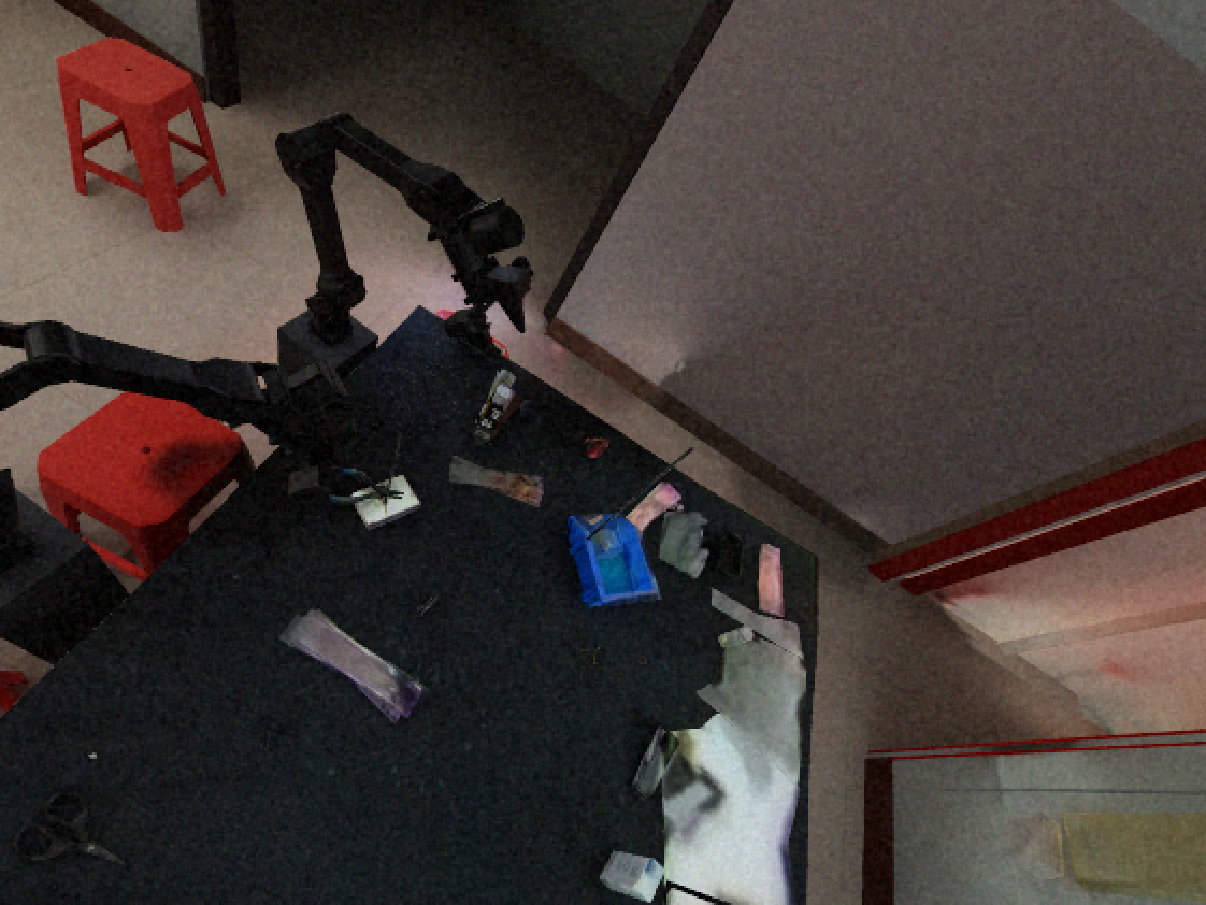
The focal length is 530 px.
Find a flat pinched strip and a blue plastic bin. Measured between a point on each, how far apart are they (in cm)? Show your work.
Flat pinched strip: at (456, 469), depth ≈ 106.1 cm
Blue plastic bin: at (635, 575), depth ≈ 106.3 cm
Difference in the image plane ≈ 41.9 cm
Depth difference = 106.3 - 106.1 = 0.2 cm
Total distance = √(difference in the image plane² + depth difference²) = √(41.9² + 0.2²) = 41.9 cm
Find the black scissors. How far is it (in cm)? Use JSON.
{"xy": [65, 845], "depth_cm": 60.2}
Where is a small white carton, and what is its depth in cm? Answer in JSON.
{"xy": [641, 880], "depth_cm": 71.6}
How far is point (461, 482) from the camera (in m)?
1.051
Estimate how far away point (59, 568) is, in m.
0.739
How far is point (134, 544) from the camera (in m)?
1.118
